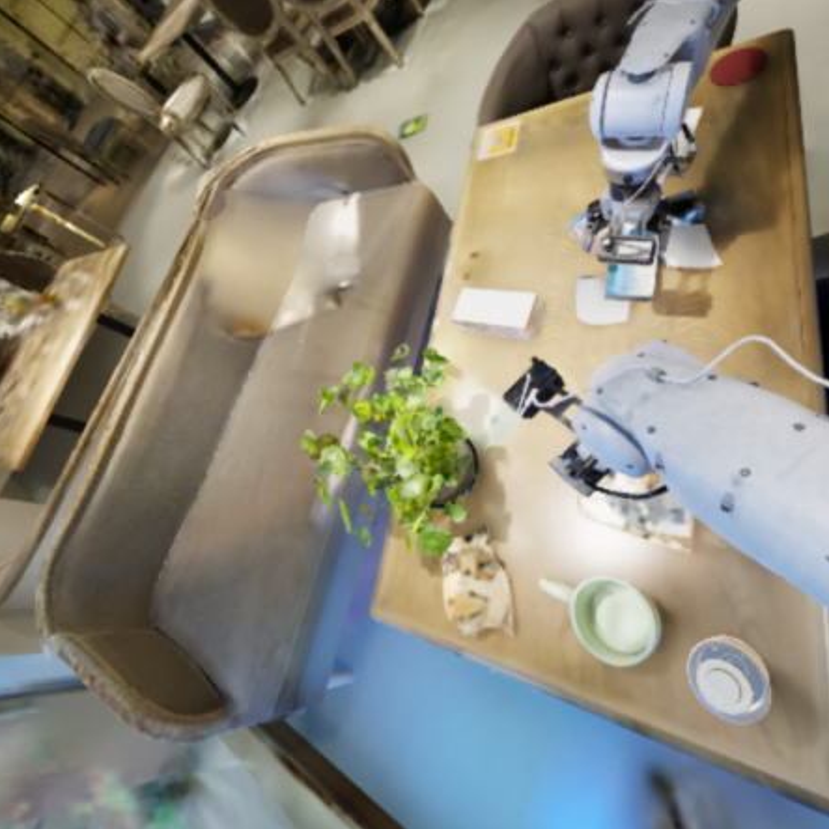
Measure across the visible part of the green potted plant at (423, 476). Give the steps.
Physical size ≈ 23.8 cm
Edges: (363, 397), (457, 521)
Size in pixels = √((457 − 363)² + (521 − 397)²) = 156 px
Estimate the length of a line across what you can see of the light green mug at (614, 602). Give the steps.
Physical size ≈ 10.0 cm
Edges: (575, 631), (636, 586)
Size in pixels = √((636 − 575)² + (631 − 586)²) = 76 px
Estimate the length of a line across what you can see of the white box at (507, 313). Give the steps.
Physical size ≈ 16.9 cm
Edges: (456, 307), (539, 317)
Size in pixels = √((539 − 456)² + (317 − 307)²) = 84 px
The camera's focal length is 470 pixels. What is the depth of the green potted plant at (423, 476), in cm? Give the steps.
Depth = focal length × physical size / size in pixels = 470 × 23.8 / 156 = 71.7 cm
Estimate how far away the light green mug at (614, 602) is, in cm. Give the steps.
Depth = focal length × physical size / size in pixels = 470 × 10.0 / 76 = 61.8 cm
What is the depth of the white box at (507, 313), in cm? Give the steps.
Depth = focal length × physical size / size in pixels = 470 × 16.9 / 84 = 94.6 cm
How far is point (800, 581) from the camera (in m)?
0.243
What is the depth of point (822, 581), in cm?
22.7
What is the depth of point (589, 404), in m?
0.392
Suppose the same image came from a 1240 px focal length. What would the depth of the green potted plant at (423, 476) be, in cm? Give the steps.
Depth = focal length × physical size / size in pixels = 1240 × 23.8 / 156 = 189.2 cm
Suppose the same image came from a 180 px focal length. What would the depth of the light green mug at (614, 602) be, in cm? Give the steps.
Depth = focal length × physical size / size in pixels = 180 × 10.0 / 76 = 23.7 cm
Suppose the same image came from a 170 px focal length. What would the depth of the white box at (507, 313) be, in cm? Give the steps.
Depth = focal length × physical size / size in pixels = 170 × 16.9 / 84 = 34.2 cm
